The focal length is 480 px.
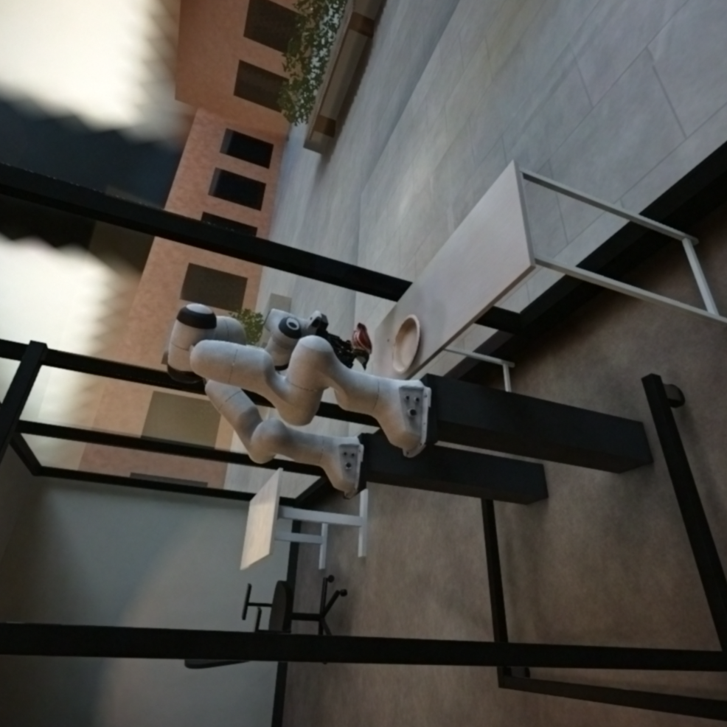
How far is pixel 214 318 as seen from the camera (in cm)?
127.6

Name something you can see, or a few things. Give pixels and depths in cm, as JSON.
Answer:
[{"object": "beige plate", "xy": [405, 339], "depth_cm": 181.3}]

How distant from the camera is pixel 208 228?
1.79 meters

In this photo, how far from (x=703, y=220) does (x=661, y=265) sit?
0.596 ft

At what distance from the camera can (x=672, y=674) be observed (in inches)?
54.60

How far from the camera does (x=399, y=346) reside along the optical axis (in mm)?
1845

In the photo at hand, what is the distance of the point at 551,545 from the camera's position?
191.4 centimetres

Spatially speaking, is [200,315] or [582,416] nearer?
[200,315]

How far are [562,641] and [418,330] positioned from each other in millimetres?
1251

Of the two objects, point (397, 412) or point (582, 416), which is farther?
point (582, 416)

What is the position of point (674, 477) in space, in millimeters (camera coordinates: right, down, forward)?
(874, 320, 1363)

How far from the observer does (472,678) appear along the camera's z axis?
218.5 centimetres

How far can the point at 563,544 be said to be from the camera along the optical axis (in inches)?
73.09

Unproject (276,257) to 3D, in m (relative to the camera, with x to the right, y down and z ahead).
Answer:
(-0.334, -0.408, 1.852)

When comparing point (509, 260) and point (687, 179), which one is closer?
point (509, 260)

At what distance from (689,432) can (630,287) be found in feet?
1.72

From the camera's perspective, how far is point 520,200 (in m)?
1.28

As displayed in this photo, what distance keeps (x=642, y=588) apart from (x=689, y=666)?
49.2 cm
